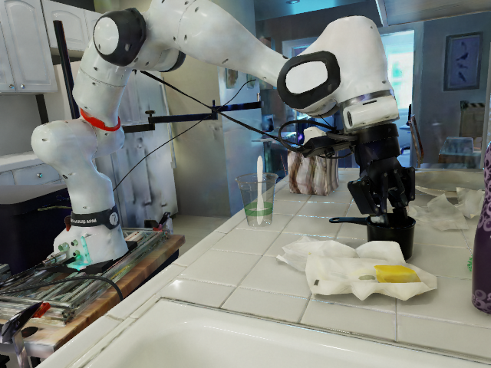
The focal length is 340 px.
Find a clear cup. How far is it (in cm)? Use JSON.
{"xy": [251, 195], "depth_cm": 71.1}
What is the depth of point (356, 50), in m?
0.517
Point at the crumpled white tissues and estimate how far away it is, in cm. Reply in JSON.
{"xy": [440, 218], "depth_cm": 69.1}
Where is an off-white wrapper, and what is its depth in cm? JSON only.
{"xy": [333, 269], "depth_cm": 52.1}
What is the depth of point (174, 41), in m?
0.665
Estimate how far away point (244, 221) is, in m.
0.792
